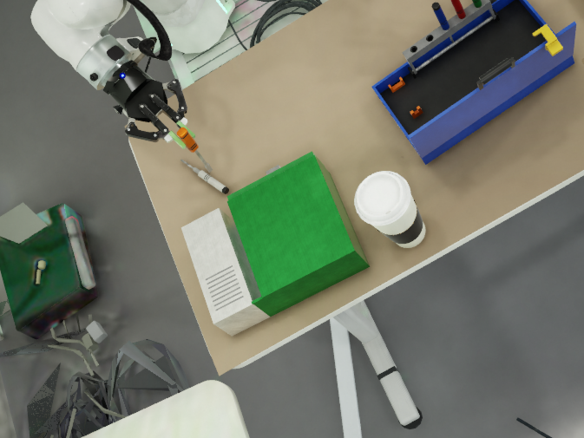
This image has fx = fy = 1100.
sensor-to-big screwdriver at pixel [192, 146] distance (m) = 1.94
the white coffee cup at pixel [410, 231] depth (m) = 1.84
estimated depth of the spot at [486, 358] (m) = 2.72
